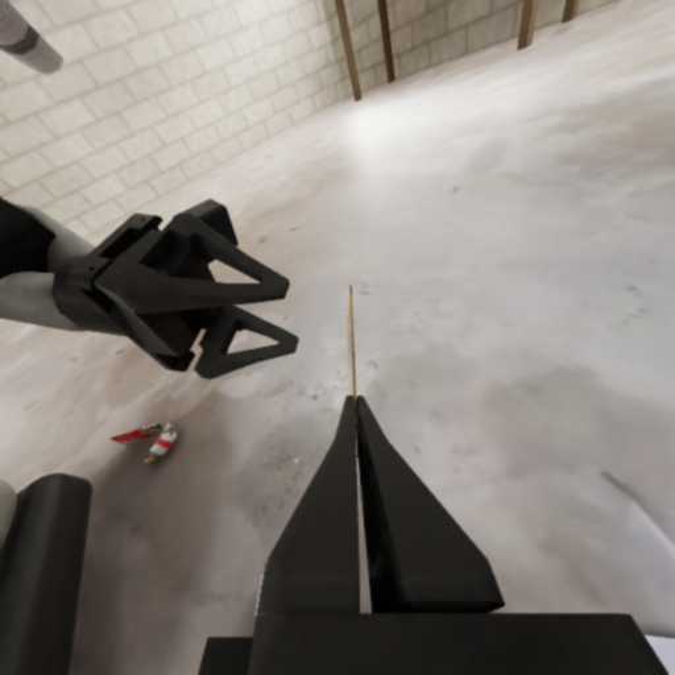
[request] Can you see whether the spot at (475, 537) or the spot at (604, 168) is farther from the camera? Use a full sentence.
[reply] Of the spot at (475, 537) and the spot at (604, 168), the more distant from the viewpoint is the spot at (604, 168).
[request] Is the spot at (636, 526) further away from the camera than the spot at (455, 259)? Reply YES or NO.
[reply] NO
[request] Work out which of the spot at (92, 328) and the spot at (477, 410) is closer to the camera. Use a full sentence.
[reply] Measured from the camera, the closer of the spot at (92, 328) and the spot at (477, 410) is the spot at (92, 328).
